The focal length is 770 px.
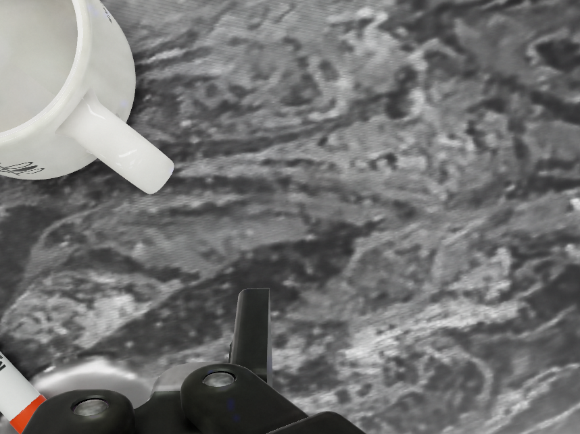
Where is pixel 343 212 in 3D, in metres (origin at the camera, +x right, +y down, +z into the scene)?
(0.028, -0.002, 0.408)

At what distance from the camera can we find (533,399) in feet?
1.363

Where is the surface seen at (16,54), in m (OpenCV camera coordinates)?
(-0.136, -0.081, 0.385)

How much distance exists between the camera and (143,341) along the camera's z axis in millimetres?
398

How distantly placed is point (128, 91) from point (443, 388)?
8.81 inches

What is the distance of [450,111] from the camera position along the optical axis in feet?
1.355

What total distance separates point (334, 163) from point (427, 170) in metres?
0.050

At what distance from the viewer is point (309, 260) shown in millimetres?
406

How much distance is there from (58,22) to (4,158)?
103mm

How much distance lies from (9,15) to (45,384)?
18.6 cm

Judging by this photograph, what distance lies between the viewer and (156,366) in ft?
1.309

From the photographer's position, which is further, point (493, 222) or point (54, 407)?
point (493, 222)

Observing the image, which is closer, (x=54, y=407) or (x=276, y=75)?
(x=54, y=407)

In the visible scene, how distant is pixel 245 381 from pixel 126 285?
0.293 m

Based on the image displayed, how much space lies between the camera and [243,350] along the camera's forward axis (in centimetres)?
13.2

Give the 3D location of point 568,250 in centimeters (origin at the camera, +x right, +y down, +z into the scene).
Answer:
(15.0, 1.8, 41.8)

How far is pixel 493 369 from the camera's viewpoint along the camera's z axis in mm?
414

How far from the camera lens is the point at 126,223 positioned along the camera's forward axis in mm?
398

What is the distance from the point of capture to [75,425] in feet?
0.349

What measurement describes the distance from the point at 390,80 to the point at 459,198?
0.073 metres

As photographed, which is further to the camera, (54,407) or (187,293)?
(187,293)
